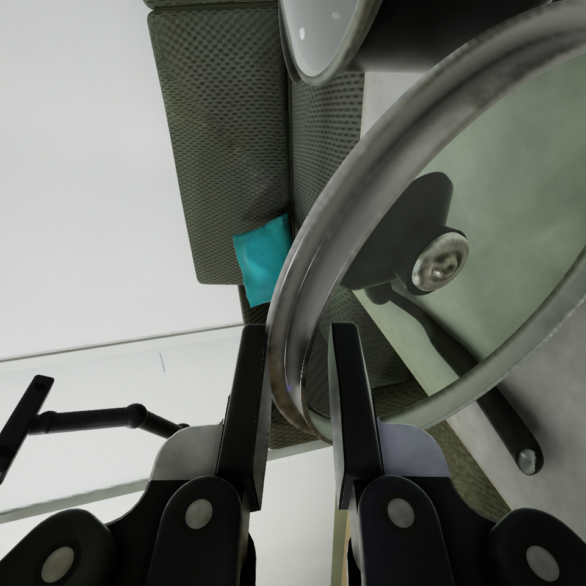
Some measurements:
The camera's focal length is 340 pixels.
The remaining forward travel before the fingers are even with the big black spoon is 45 mm.
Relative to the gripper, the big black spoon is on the right.
